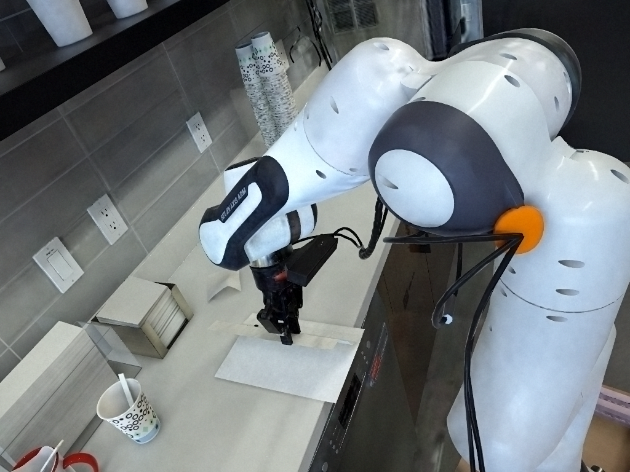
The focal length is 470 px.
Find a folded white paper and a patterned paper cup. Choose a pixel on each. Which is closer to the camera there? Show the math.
Folded white paper: pixel (317, 358), depth ≈ 98.5 cm
Patterned paper cup: pixel (141, 414), depth ≈ 89.5 cm
Compare the depths: 89.5 < 98.5
Answer: patterned paper cup
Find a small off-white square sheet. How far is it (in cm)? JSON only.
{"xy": [229, 279], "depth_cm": 123.3}
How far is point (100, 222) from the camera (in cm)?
114.8
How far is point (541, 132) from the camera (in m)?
0.35
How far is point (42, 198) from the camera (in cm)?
102.0
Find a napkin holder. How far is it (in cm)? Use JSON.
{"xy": [131, 338], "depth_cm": 109.4}
